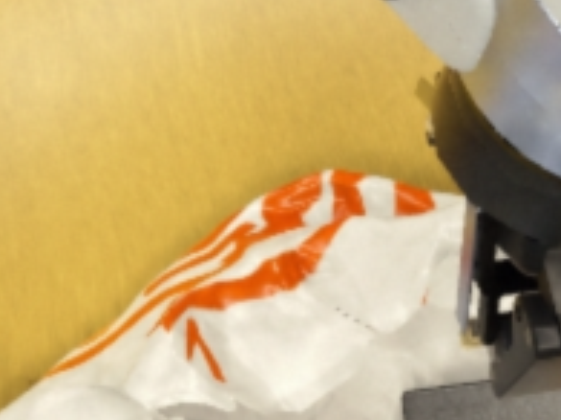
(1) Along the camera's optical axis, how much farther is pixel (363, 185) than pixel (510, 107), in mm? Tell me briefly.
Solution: Looks like 345 millimeters.
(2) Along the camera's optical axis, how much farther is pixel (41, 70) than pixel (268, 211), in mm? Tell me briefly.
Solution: Looks like 105 millimeters.
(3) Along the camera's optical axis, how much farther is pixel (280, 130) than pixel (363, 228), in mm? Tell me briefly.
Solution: Looks like 122 millimeters.
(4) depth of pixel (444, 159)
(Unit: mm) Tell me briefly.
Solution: Estimated at 246 millimeters.
